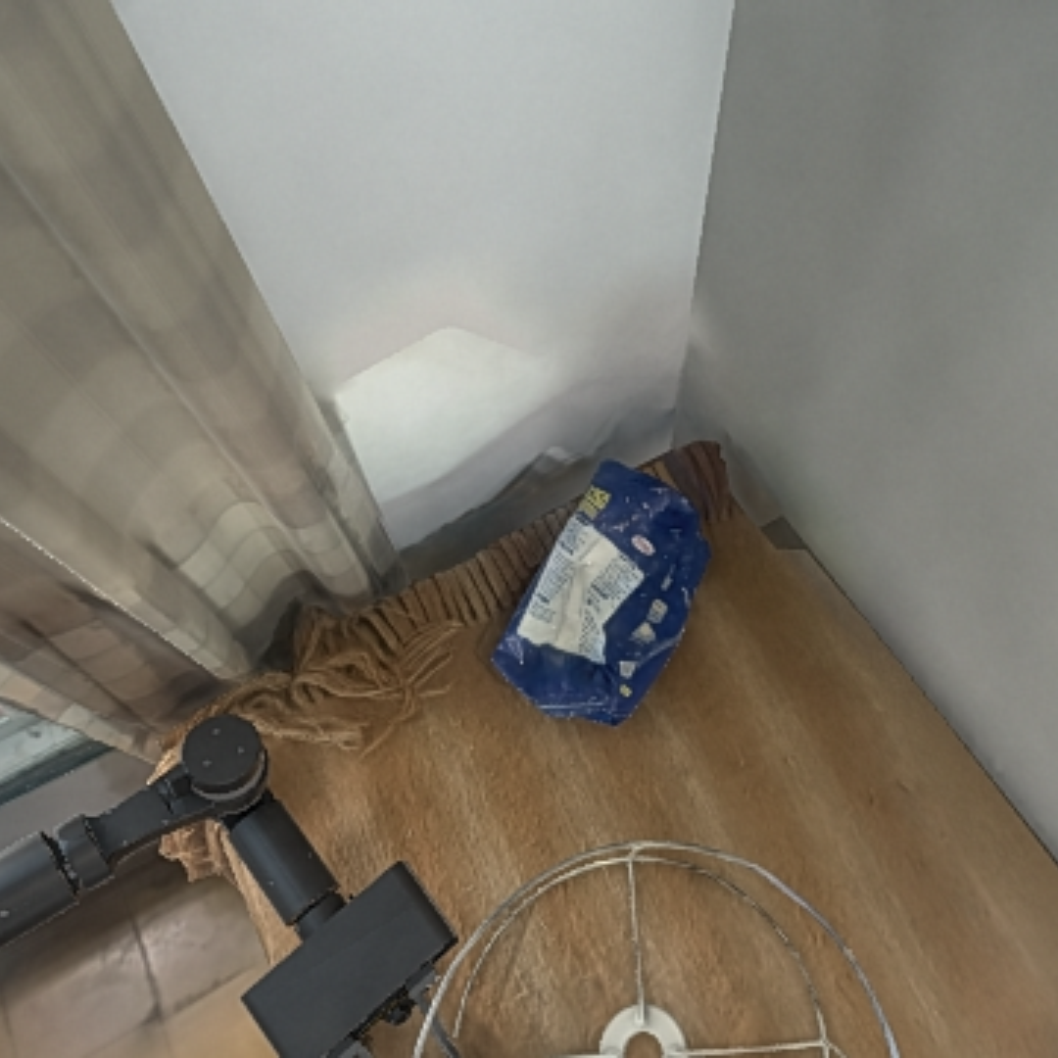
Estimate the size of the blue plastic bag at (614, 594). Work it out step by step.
Physical size ≈ 27.4 cm
Edges: (546, 713), (675, 490)
Size in pixels = √((675 − 546)² + (713 − 490)²) = 258 px
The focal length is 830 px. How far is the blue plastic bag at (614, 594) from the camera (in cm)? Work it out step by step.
Depth = focal length × physical size / size in pixels = 830 × 27.4 / 258 = 88.1 cm
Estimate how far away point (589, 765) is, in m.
0.81
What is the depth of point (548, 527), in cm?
91.3
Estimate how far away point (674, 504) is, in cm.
89.6
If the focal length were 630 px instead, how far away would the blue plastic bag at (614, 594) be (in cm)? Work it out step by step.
Depth = focal length × physical size / size in pixels = 630 × 27.4 / 258 = 66.9 cm
